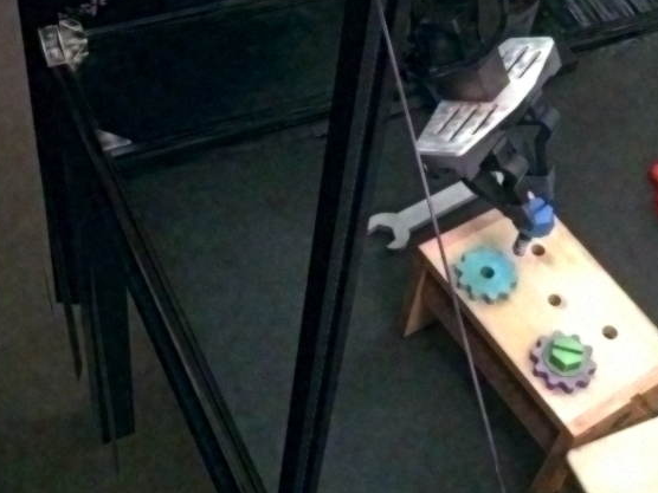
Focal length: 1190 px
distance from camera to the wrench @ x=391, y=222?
116.1 centimetres.
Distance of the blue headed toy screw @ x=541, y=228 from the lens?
91.6 centimetres.
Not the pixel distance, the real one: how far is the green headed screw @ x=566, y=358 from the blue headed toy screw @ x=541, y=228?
10.3 centimetres.
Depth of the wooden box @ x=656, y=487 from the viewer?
90.1 centimetres.
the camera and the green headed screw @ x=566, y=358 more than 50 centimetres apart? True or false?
True.
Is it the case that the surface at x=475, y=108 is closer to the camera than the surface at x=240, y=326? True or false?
True.
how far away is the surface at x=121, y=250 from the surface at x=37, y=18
27.2 centimetres.
